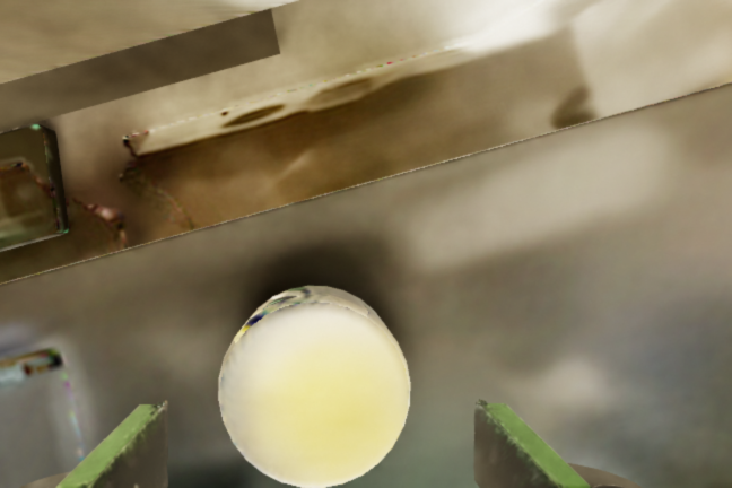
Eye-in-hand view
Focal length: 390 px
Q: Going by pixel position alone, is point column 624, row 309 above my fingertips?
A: Yes.
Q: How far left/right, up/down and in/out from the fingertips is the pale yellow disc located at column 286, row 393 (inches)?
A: Shift 0.5 inches to the left, 0.2 inches up and 0.4 inches forward.
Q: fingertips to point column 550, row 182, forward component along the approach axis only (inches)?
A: Around 1.5 inches forward.
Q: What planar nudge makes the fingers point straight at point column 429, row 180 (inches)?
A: Jog 1.7 inches to the right and 3.1 inches up.
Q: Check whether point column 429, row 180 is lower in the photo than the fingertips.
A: No.
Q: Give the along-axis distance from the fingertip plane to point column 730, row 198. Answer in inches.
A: Around 1.5 inches to go.
